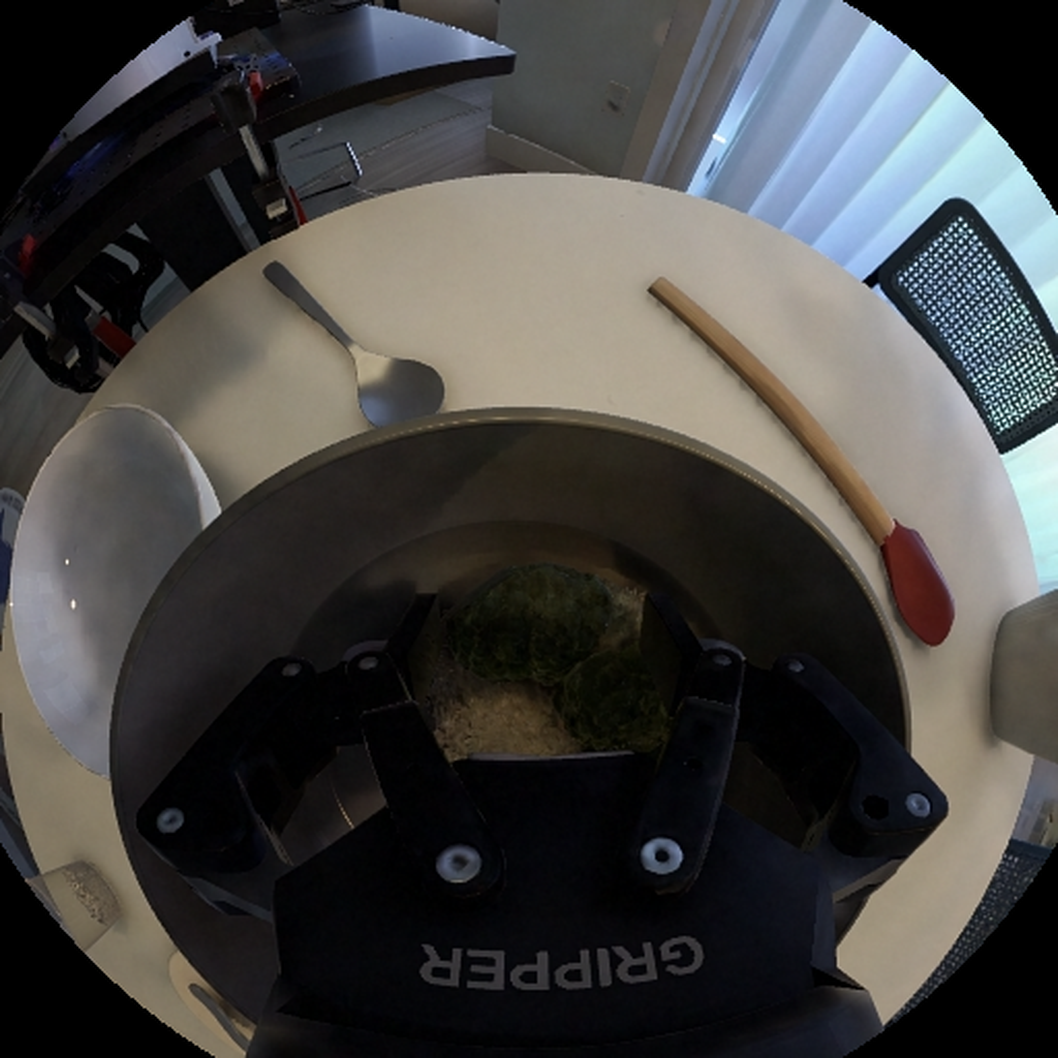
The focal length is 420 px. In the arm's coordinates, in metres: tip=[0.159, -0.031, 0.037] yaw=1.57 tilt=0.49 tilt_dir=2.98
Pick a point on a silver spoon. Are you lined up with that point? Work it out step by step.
Silver spoon: pixel (410, 391)
Where the gripper would land: (534, 610)
Gap right in the image ≈ -0.059 m
Gap up in the image ≈ 0.103 m
Image right, in the arm's axes = (cos(yaw), sin(yaw)) = (cos(1.57), sin(1.57)) = (0.001, 1.000)
Image up, in the arm's axes = (-sin(yaw), cos(yaw)) = (-1.000, 0.001)
Move = gap right × image right + gap up × image up = -0.059 × (0.001, 1.000) + 0.103 × (-1.000, 0.001) = (-0.103, -0.059) m
Target = tip + move = (0.159, -0.031) + (-0.103, -0.059) = (0.056, -0.090) m
Length of the move = √((-0.103)² + (-0.059)²) = 0.119 m
Lined up (within 0.02 m)? 0.119 ≥ 0.02, so no
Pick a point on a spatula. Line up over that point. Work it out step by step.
Spatula: pixel (932, 596)
Where the gripper would land: (534, 610)
Gap right in the image ≈ 0.272 m
Gap up in the image ≈ -0.010 m (measured parallel to the ground, though from here the point appears above the landing spot)
Image right, in the arm's axes = (cos(yaw), sin(yaw)) = (cos(1.57), sin(1.57)) = (0.001, 1.000)
Image up, in the arm's axes = (-sin(yaw), cos(yaw)) = (-1.000, 0.001)
Move = gap right × image right + gap up × image up = 0.272 × (0.001, 1.000) + (-0.010) × (-1.000, 0.001) = (0.010, 0.272) m
Target = tip + move = (0.159, -0.031) + (0.010, 0.272) = (0.169, 0.241) m
Length of the move = √(0.010² + 0.272²) = 0.272 m
Lined up before moving (within 0.02 m)? 0.272 ≥ 0.02, so no
